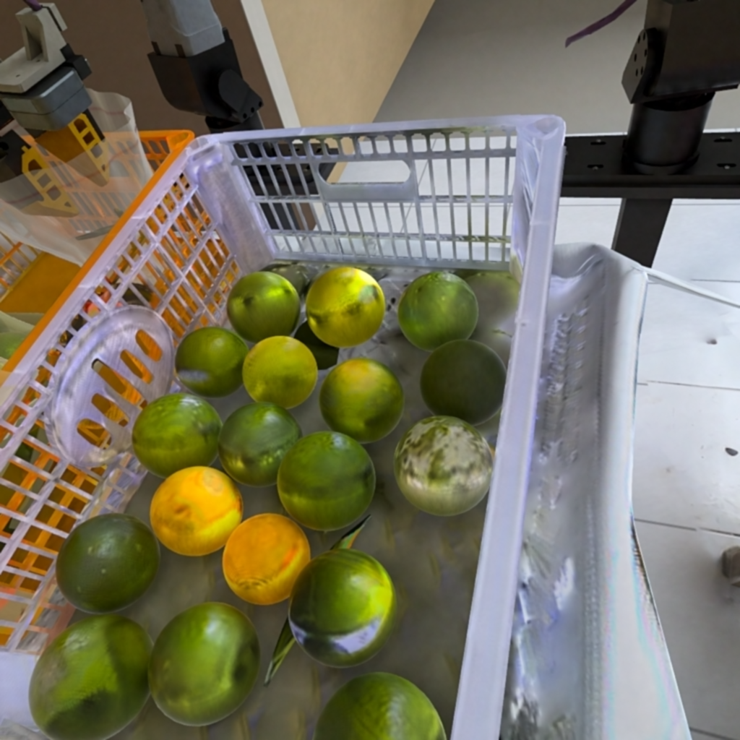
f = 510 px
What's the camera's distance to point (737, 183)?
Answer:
45.7 cm
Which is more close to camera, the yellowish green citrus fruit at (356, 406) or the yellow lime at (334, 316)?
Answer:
The yellowish green citrus fruit
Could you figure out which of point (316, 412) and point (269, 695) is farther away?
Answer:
Point (316, 412)
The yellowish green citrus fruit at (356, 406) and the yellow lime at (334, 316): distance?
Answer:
8.3 cm
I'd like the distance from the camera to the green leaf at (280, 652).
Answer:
29.6 cm
